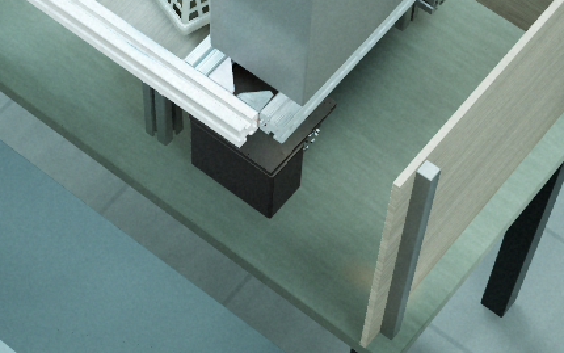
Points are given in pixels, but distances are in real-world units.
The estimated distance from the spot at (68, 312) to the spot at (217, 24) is 0.42 m.
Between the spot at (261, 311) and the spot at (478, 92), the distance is 1.20 m.
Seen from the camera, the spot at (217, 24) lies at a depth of 1.89 m.
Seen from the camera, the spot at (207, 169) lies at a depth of 2.02 m.
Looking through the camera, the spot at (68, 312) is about 1.92 m away.
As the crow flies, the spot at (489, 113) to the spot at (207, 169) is 0.46 m.
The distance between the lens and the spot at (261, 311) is 2.75 m.
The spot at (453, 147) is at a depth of 1.66 m.
